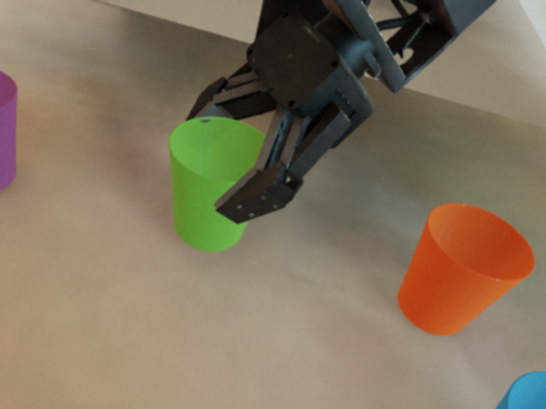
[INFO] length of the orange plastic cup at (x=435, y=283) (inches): 4
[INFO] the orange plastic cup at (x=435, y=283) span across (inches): 3
